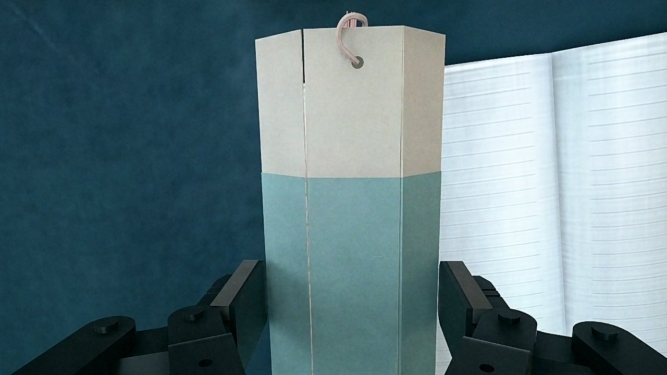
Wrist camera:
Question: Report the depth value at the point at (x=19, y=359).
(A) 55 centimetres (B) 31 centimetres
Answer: B

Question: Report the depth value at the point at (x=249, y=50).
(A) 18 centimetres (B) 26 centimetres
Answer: B

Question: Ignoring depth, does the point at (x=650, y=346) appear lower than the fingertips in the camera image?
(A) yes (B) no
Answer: A

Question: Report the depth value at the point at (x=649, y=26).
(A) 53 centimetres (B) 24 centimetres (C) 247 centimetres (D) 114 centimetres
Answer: B

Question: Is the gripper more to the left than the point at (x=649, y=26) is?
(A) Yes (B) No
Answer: A

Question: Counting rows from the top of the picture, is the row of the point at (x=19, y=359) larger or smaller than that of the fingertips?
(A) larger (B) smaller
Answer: A

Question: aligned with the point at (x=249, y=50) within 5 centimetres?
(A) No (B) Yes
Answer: A

